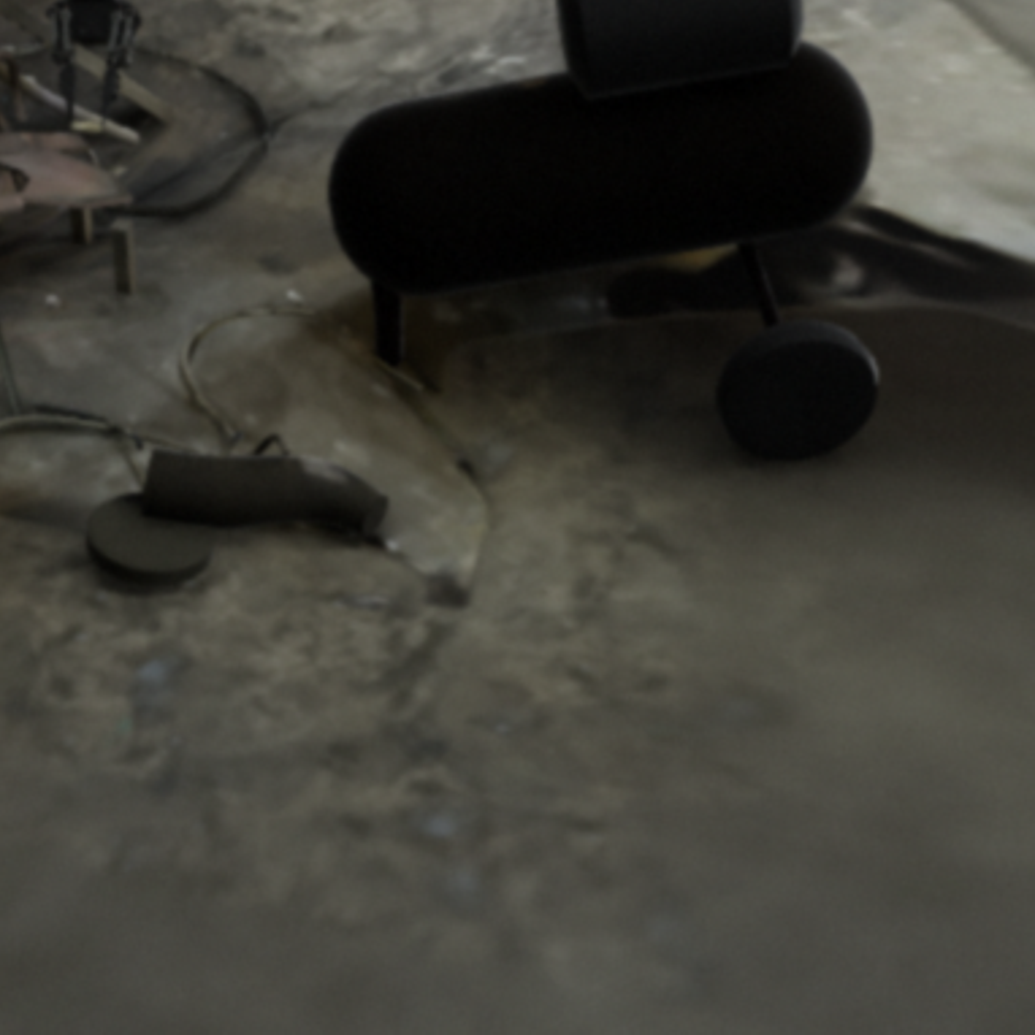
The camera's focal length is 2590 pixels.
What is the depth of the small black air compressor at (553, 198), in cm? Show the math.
Actual size ≈ 47.5 cm
Edges: (328, 203), (858, 192)
Size in pixels = sqrt((858 - 328)^2 + (203 - 192)^2) = 530 px
Depth = focal length * actual size / size in pixels = 2590 * 47.5 / 530 = 232.1 cm
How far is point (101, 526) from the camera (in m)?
2.206
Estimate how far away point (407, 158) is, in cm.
227.9
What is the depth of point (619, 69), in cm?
223.0
